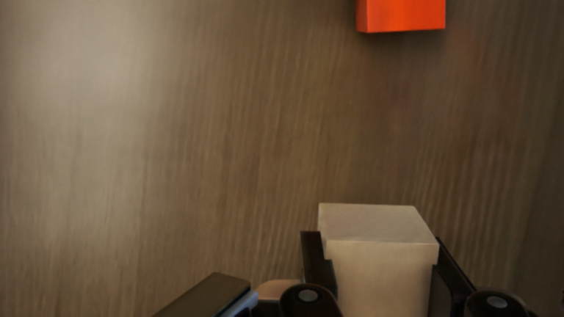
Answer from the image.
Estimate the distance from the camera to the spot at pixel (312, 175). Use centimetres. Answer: around 25.2 centimeters
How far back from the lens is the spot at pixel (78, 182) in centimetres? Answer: around 25.1 centimeters
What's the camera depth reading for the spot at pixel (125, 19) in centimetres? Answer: around 23.4 centimeters
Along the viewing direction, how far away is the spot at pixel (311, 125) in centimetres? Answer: around 24.7 centimeters
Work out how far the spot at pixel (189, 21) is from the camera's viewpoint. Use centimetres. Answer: around 23.5 centimeters
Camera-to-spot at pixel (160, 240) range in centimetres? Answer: around 25.8 centimeters
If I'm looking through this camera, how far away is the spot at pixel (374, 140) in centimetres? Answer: around 24.9 centimeters
